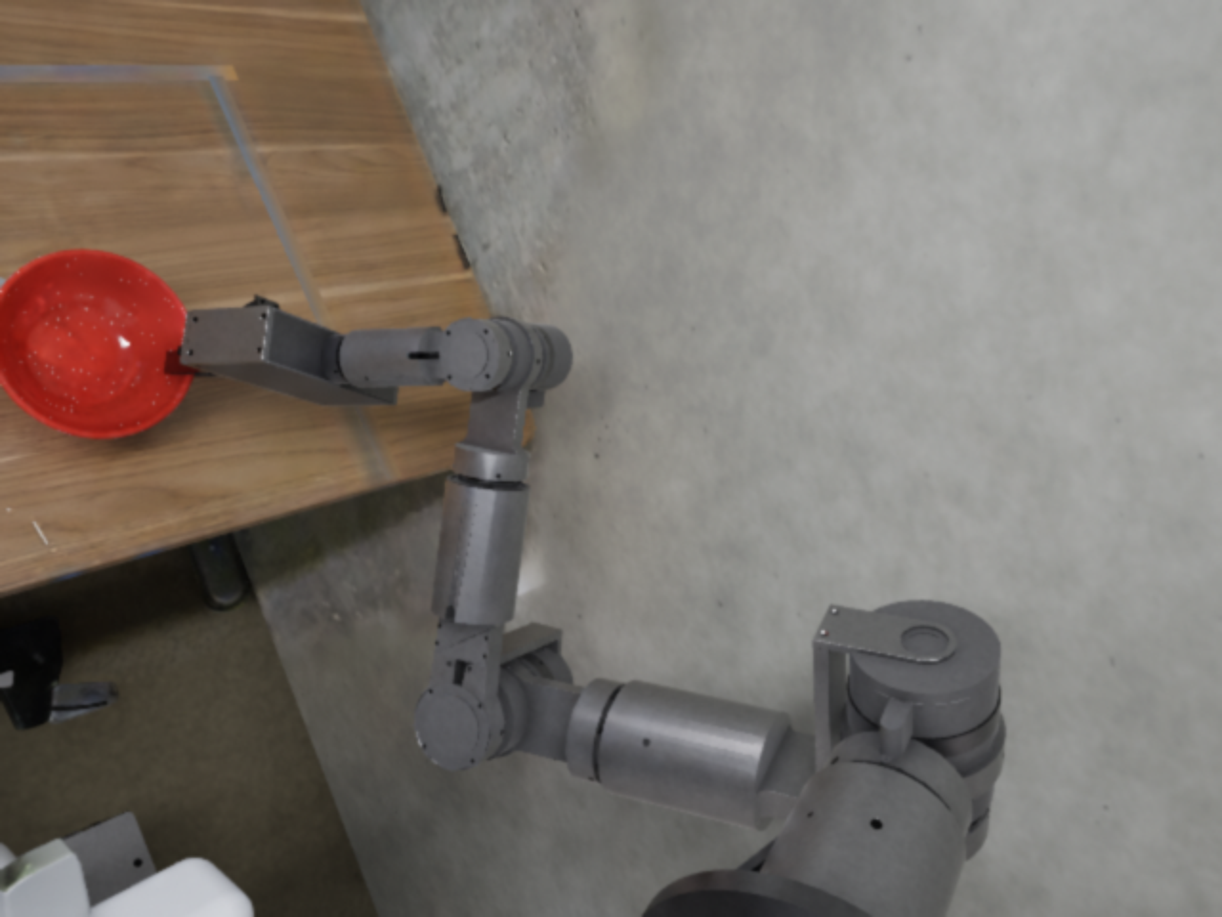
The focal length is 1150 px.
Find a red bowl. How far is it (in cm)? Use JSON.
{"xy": [65, 339], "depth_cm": 99.0}
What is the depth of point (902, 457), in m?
1.06
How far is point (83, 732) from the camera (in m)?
1.74
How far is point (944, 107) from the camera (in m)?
0.96
